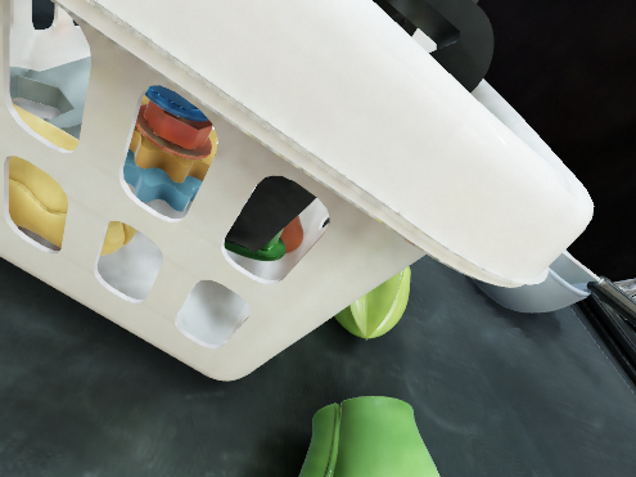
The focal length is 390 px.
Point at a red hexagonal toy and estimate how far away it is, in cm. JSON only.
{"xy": [186, 144], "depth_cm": 16.5}
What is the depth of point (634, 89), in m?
0.392
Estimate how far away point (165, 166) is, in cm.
16.7
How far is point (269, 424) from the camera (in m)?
0.140
